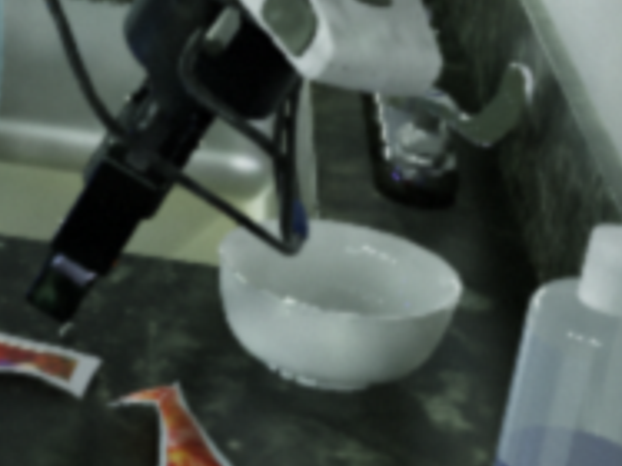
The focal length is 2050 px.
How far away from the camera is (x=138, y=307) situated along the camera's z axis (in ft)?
3.363

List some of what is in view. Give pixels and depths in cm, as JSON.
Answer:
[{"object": "white bowl", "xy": [340, 334], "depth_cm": 93.2}, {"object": "clear bottle", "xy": [607, 454], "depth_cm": 69.9}, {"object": "wrapper", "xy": [71, 377], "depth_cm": 93.1}]

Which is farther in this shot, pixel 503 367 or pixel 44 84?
pixel 44 84

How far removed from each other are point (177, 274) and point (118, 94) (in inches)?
22.04

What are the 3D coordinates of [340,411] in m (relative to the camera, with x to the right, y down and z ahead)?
(0.014, 0.083, 0.953)

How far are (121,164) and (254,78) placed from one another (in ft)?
0.216

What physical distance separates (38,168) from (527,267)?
1.815 ft

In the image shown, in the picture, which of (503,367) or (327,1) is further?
(503,367)

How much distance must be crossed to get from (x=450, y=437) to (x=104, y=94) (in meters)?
0.732

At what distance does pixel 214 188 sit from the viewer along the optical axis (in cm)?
162.0

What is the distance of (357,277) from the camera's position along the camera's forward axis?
3.394 ft

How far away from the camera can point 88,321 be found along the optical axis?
100.0 cm

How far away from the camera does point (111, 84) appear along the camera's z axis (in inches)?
63.36

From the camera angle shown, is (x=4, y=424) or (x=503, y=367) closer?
(x=4, y=424)

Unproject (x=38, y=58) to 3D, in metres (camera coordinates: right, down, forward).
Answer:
(-0.213, -0.137, 1.601)

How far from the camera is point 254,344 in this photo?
95.7 centimetres

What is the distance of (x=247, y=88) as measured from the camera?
0.833 metres

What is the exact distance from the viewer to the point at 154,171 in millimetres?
817
